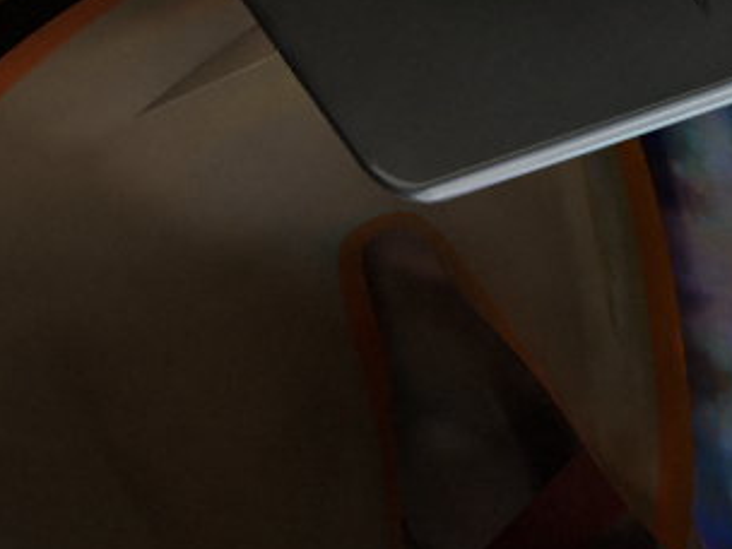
Query: Estimate how far pixel x=111, y=227 lies from pixel x=475, y=422 in the physical scene.
[A] 43 cm [B] 24 cm
Result: B
Query: please estimate depth for pixel x=475, y=422
[A] 241 cm [B] 123 cm
Result: B
Query: Looking at this photo, what's the depth of pixel x=198, y=396?
[A] 109 cm [B] 202 cm [C] 59 cm [D] 32 cm
Result: A
Query: Has pixel x=22, y=465 got more than 240 cm of space between it and the camera?
[A] Yes [B] No
Result: B
Query: depth of pixel x=502, y=191
[A] 108 cm [B] 187 cm
Result: A
Query: What's the camera depth reading for pixel x=660, y=239?
[A] 11 cm [B] 96 cm [C] 47 cm [D] 23 cm
Result: B
Query: Pixel x=502, y=191 is how far from pixel x=22, y=465?
[A] 12 cm [B] 7 cm [C] 19 cm [D] 30 cm
Result: C
